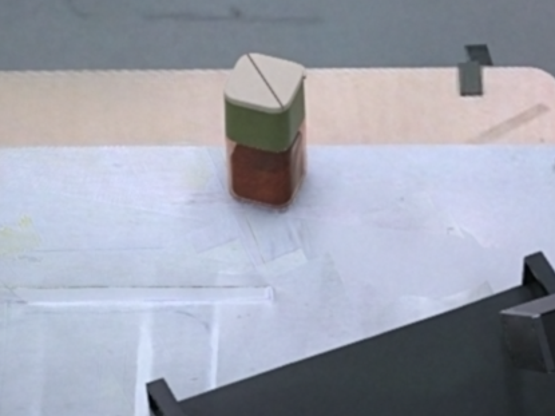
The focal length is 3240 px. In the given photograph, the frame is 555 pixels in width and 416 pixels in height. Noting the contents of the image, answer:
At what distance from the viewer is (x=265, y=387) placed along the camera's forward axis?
2.470 metres

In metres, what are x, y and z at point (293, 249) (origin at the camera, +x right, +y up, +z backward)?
(0.014, -0.035, -2.773)

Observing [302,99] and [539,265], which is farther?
[302,99]

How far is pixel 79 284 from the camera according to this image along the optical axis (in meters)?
2.751

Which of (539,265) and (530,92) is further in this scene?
(530,92)

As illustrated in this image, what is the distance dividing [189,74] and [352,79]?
0.488 ft

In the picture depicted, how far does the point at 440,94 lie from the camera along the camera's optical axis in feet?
9.603

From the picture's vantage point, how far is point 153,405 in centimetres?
245.3

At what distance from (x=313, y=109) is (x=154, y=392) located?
55.5 cm

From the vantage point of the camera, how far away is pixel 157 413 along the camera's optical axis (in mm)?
2456

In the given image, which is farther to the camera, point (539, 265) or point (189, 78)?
point (189, 78)

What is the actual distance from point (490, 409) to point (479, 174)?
42.2 cm

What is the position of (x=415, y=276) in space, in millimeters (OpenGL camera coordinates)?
(117, -58, -2748)

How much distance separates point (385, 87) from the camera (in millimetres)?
2934

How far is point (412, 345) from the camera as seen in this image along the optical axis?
249.5cm

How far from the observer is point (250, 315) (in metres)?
2.722

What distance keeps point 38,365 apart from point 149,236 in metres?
0.170
